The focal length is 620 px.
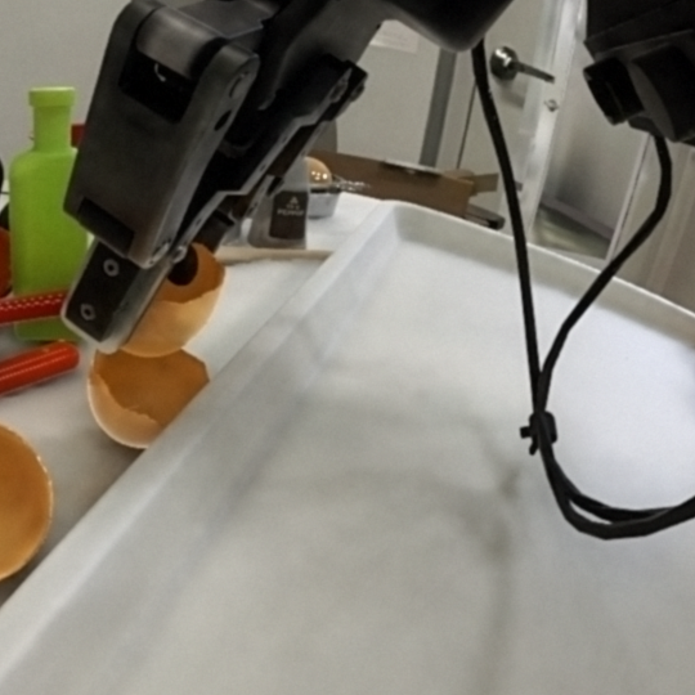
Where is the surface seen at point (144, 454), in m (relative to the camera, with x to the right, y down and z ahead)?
(-0.057, 0.030, 0.165)

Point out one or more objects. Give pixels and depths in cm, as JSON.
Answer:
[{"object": "eggshell", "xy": [162, 330], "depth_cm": 18.1}]

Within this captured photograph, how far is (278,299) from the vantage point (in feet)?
1.221

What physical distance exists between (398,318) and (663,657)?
0.240 meters

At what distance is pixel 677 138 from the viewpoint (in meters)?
0.114

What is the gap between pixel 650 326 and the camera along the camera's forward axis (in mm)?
529

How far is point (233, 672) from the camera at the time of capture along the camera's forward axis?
136mm

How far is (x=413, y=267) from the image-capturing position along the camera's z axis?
18.84 inches

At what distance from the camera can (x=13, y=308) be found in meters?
0.234

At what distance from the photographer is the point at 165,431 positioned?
177mm

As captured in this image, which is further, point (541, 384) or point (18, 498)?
point (541, 384)

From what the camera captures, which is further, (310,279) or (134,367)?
(310,279)

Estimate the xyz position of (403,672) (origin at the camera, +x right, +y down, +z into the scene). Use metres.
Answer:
(0.019, 0.085, 0.150)

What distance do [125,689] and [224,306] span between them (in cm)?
24.7

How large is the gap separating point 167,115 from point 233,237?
347mm

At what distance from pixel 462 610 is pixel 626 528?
5.6 cm

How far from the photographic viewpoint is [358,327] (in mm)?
346

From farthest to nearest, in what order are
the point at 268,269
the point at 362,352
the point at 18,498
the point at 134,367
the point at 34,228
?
the point at 268,269, the point at 362,352, the point at 34,228, the point at 134,367, the point at 18,498
